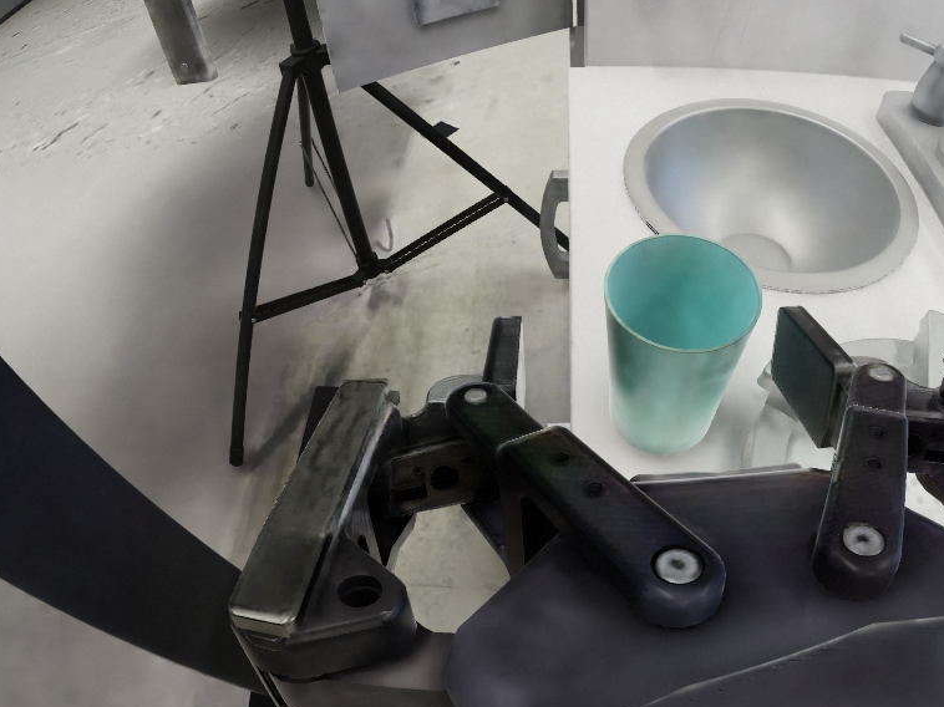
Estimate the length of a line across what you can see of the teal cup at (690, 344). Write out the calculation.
Real size ≈ 4.2 cm
Edges: (607, 344), (746, 344)
Size in the image = 746 - 607 = 139 px
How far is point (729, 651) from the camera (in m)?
0.06
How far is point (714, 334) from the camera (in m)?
0.21
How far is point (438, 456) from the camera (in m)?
0.11
